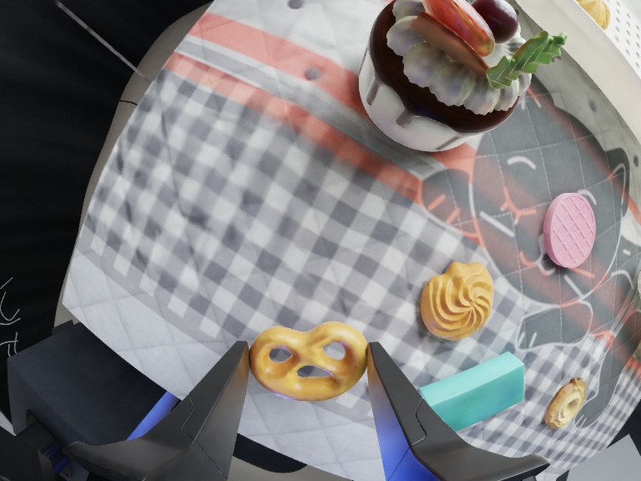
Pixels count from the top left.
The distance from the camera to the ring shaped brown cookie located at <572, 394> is 6 inches.
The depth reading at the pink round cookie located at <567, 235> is 5 inches.
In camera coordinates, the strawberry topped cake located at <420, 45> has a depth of 3 inches.
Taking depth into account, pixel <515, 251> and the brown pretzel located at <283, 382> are 5 inches apart.
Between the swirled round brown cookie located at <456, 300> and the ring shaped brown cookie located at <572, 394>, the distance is 6 inches.
